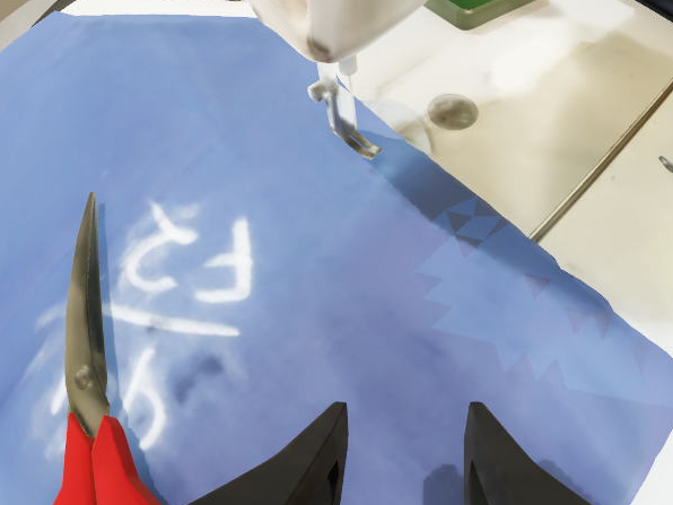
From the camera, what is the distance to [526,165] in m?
0.193

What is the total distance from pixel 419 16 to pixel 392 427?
22.8 centimetres

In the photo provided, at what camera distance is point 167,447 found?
16.0 cm

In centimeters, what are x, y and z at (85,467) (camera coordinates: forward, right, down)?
(14.7, -9.9, 8.1)

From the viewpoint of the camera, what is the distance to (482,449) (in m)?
0.080

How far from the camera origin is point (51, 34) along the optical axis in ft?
1.020

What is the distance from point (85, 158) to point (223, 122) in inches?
3.38

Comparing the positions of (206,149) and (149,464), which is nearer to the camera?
(149,464)

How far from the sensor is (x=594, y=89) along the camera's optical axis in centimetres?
20.9

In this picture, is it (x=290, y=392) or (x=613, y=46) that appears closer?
(x=290, y=392)

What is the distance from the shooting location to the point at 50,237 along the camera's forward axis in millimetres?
212

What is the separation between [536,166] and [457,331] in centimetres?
8.7

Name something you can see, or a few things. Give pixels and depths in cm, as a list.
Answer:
- red scissors (111, 479): 14.4 cm

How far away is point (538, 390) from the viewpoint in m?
0.150

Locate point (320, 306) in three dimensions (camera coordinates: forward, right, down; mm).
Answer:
(177, -6, 21)

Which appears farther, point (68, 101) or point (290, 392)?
point (68, 101)

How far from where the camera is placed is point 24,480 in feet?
0.519

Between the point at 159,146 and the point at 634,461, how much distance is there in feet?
0.841
